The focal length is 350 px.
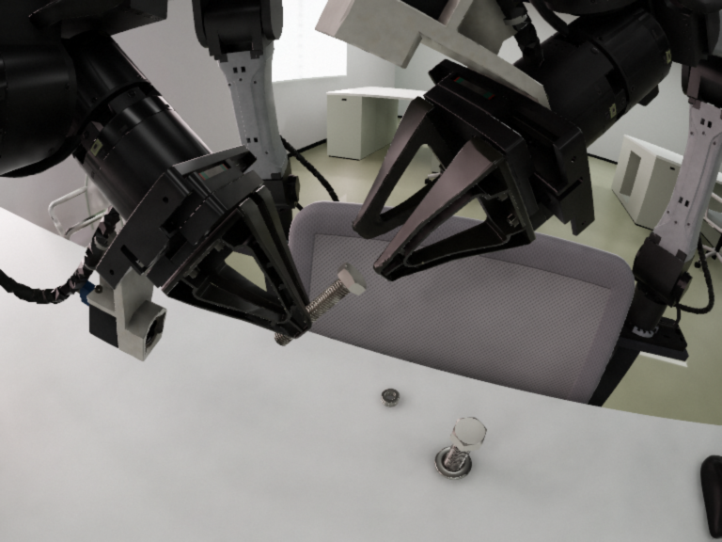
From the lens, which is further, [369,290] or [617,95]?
[369,290]

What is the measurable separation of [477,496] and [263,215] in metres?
0.295

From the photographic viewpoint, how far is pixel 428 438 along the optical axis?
0.317 meters

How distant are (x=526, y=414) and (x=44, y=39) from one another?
477 millimetres

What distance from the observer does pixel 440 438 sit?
0.317 m

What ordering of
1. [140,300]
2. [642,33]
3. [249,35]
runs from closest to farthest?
[642,33] → [140,300] → [249,35]

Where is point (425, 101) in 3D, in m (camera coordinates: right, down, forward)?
(0.031, -0.083, 0.155)

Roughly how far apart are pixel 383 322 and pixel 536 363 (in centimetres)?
20.2

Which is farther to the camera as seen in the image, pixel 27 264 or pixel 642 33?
pixel 27 264

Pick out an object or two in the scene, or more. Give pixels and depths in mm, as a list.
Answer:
- large silver washer [463, 470]: 280 mm

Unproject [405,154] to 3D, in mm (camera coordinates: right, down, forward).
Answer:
(22, -56, 162)

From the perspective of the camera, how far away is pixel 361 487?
27.3 centimetres

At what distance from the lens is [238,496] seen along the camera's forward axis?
0.256 m

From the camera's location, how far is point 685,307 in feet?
1.313

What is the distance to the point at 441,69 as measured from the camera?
16.4 cm

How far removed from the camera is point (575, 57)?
0.117 m

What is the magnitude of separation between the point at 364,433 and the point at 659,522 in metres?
0.341

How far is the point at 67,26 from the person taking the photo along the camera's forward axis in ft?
0.309
